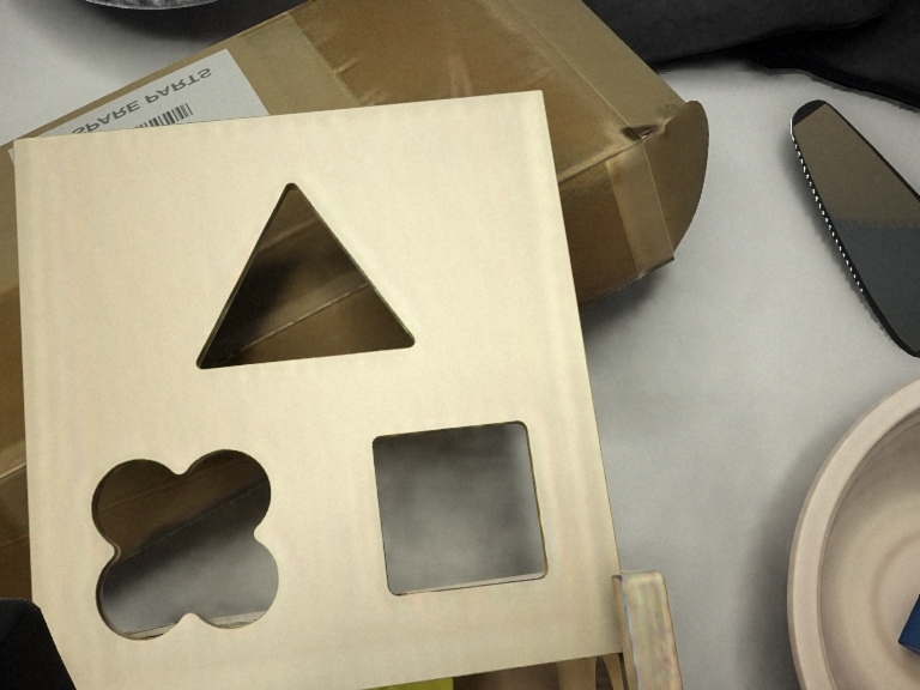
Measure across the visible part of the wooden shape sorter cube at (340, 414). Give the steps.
Actual size ≈ 12.5 cm
Edges: (25, 444), (591, 391)
Size in the image = √((591 - 25)² + (444 - 391)²) = 568 px
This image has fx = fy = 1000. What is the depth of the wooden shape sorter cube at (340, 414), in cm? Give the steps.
Depth = focal length × actual size / size in the image = 1000 × 12.5 / 568 = 22.0 cm
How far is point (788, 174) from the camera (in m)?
0.380
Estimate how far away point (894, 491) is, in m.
0.352
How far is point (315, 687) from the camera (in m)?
0.209
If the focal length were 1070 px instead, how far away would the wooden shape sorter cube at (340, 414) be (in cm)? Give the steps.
Depth = focal length × actual size / size in the image = 1070 × 12.5 / 568 = 23.5 cm
